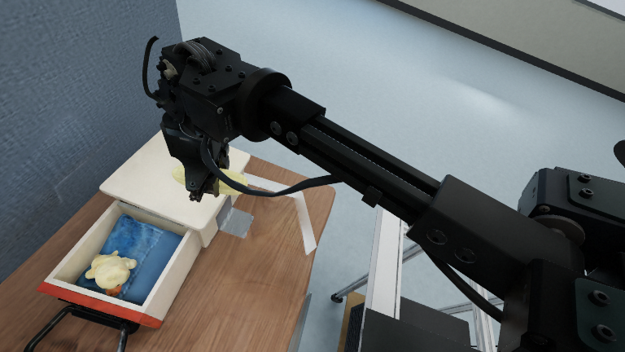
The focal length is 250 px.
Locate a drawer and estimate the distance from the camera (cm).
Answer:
[96, 304], 27.5 cm

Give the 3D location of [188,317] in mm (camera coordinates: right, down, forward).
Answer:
(-179, 204, 358)

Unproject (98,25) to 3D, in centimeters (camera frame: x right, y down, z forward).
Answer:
(-28.5, -19.9, 32.9)

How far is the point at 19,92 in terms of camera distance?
0.275 meters

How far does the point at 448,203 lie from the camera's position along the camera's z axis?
0.375ft

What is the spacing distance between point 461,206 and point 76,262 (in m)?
0.417

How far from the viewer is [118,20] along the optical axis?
35.3 cm

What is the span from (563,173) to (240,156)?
1.263 ft

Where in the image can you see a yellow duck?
(105, 267)

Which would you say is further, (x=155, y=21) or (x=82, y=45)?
(x=155, y=21)

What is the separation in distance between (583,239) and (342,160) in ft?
0.373

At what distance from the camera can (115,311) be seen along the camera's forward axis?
27.6 centimetres

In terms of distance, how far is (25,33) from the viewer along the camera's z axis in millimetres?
261

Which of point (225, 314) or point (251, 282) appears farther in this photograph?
point (251, 282)

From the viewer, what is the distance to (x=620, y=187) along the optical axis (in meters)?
0.114

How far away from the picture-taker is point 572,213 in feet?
0.359

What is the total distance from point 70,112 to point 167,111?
0.233 m

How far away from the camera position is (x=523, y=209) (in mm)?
133

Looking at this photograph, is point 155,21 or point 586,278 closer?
point 586,278
